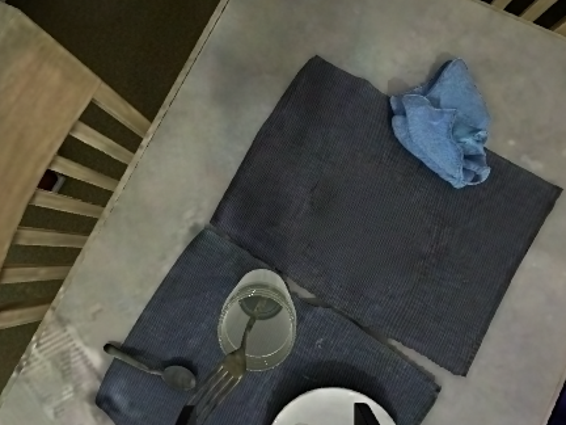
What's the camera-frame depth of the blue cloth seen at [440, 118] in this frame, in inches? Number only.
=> 12.6
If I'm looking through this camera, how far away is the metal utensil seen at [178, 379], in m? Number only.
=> 0.273
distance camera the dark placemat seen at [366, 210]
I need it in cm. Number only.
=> 34.0
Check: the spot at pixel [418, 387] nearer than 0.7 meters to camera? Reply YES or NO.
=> YES
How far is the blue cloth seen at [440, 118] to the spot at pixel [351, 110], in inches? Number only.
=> 4.7
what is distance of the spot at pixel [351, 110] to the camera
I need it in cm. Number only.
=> 36.1
